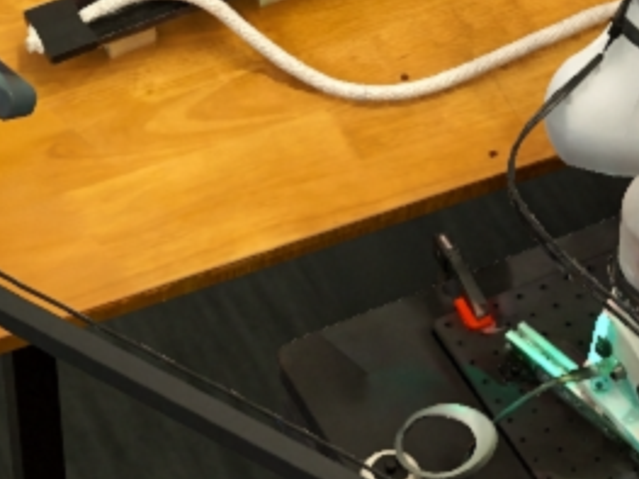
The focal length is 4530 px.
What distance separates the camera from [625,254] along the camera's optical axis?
13.340 feet

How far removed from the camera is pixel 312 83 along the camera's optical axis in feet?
14.681

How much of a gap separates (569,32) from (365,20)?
0.205 meters

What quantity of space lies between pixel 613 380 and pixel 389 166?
1.233ft

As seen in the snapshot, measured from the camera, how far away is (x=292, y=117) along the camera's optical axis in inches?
175.69

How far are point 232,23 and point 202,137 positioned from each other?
0.394 feet

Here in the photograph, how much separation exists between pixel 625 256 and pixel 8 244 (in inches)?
25.37

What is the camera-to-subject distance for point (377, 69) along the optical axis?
4.503m

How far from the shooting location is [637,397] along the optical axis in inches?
163.24

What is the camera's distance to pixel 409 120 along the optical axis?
446.0 cm

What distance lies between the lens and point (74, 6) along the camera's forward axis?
4.485 metres

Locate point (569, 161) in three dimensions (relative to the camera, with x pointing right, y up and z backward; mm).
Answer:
(218, 68, -3944)

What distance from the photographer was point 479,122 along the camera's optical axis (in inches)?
175.47

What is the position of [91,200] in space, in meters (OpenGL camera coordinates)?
(-0.222, 0.038, -4.395)

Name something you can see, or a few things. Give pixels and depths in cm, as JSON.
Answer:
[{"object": "controller", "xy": [474, 419], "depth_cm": 411.1}, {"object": "long black grooved rail", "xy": [59, 32], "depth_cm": 446.3}, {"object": "white rope", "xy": [389, 93], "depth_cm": 446.4}]
